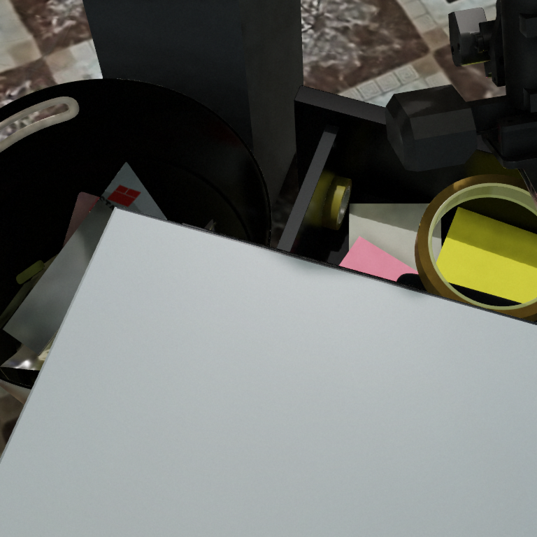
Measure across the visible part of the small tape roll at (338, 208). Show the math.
Actual span ≈ 4.4 cm
Edge pixels: (329, 228), (343, 177)
Span in the image = √((343 - 329)² + (228 - 177)²) = 53 px
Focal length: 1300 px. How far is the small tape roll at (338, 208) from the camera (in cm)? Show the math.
Depth = focal length · actual span / span in the image = 1300 · 4.4 / 53 = 107.9 cm
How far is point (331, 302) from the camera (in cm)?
68.3
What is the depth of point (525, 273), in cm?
104.3
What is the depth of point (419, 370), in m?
0.662
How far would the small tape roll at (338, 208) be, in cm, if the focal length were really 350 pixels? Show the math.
Depth = focal length · actual span / span in the image = 350 · 4.4 / 53 = 29.1 cm
